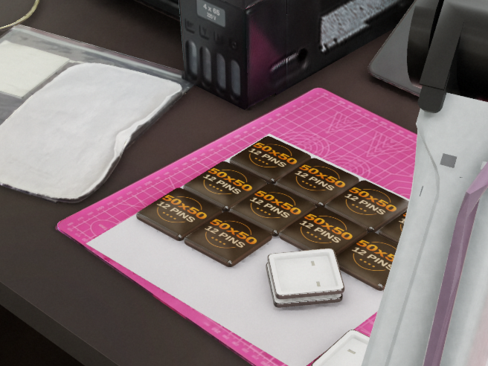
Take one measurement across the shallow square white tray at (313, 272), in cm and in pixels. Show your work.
Actual span ≈ 5.0 cm
Edges: (270, 277), (339, 270)
Span in the image = √((339 - 270)² + (277 - 270)²) = 69 px
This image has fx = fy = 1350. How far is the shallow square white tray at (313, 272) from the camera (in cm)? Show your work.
Distance from the camera = focal length × actual span / span in the image = 1350 × 5.0 / 69 = 97.8 cm
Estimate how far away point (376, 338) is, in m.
0.607
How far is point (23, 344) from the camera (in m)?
1.789
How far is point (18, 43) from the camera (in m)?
1.309
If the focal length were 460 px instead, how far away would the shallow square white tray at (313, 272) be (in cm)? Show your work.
Distance from the camera = focal length × actual span / span in the image = 460 × 5.0 / 69 = 33.3 cm
